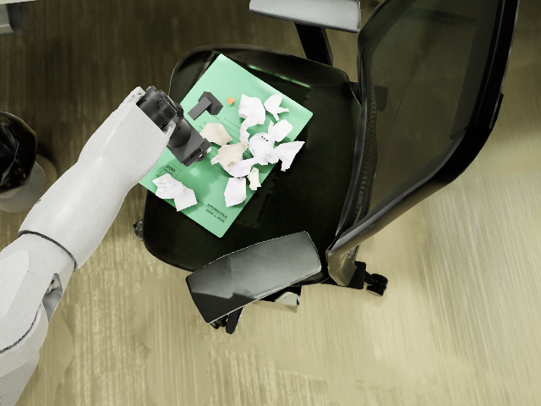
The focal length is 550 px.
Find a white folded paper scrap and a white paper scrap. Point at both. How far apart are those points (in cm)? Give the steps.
White folded paper scrap: at (187, 200), depth ≈ 114.6 cm
White paper scrap: at (259, 146), depth ≈ 117.1 cm
Difference in the image plane ≈ 18.9 cm
Depth difference = 117.1 - 114.6 = 2.5 cm
Distance = sqrt(difference in the image plane^2 + depth difference^2) = sqrt(18.9^2 + 2.5^2) = 19.1 cm
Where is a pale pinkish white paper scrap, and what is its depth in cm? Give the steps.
Location: (234, 189)
Edge pixels: (234, 178), (234, 204)
Size in the image = 204 - 178 = 26 px
Actual size ≈ 5.7 cm
Depth = focal length * actual size / size in the image = 550 * 5.7 / 26 = 120.6 cm
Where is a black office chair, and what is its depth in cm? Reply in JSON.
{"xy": [442, 79], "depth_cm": 69.8}
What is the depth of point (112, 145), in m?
0.837
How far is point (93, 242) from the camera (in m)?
0.783
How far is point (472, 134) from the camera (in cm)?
59.5
